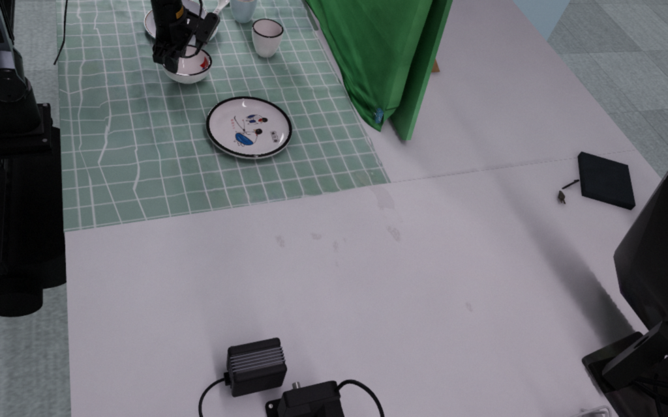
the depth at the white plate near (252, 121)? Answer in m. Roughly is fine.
1.21 m or so.
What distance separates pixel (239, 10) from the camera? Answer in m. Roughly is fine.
1.39 m, roughly.
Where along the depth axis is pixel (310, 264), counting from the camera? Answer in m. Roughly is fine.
The depth is 1.02 m.
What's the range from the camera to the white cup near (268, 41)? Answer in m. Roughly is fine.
It's about 1.31 m away.
